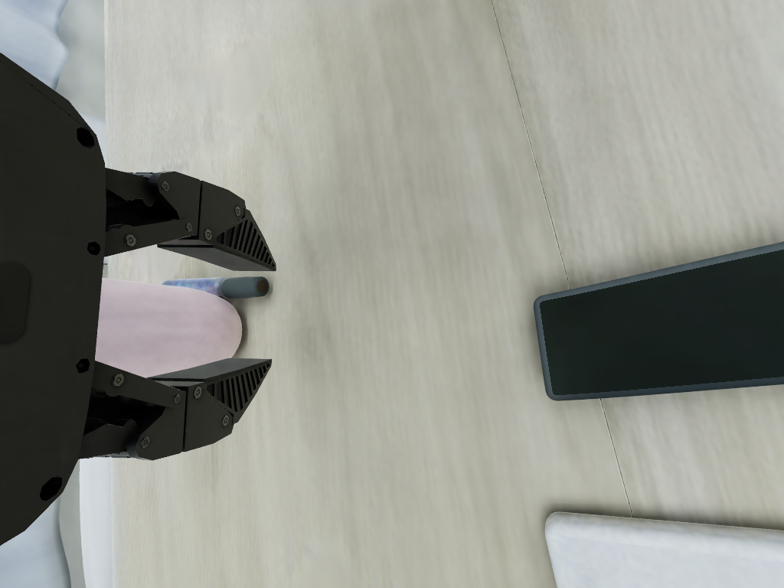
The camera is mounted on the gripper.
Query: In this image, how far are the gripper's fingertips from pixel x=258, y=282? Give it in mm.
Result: About 51 millimeters.
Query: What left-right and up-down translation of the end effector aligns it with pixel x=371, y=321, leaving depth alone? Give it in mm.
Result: That's 73 millimeters to the right and 4 millimeters down.
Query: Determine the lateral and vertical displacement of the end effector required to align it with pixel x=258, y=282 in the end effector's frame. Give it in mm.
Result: The in-plane displacement from the gripper axis to pixel x=258, y=282 amounts to 17 millimeters to the left and 25 millimeters up.
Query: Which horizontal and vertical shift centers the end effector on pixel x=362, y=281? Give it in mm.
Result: The offset is 66 millimeters to the right and 22 millimeters up.
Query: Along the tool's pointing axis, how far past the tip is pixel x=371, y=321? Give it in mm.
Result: 10 millimeters or so.
